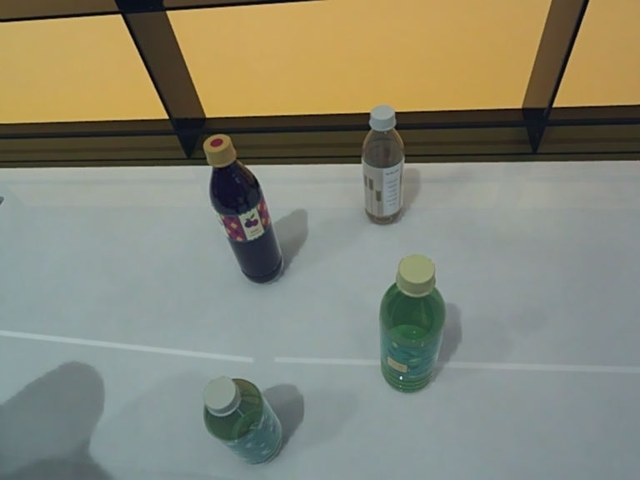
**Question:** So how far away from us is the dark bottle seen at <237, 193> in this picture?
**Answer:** 50.3 cm

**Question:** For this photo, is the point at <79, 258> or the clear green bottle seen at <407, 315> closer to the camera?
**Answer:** the clear green bottle seen at <407, 315>

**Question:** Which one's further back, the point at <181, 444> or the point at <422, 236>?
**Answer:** the point at <422, 236>

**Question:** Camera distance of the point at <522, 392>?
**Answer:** 51.1 cm

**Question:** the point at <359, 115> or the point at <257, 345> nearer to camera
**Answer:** the point at <257, 345>

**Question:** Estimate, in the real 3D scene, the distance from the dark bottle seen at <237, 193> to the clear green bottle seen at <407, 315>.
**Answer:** 23.4 cm

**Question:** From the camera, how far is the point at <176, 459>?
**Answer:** 51.0 cm

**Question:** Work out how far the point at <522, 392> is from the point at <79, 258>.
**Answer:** 66.0 cm

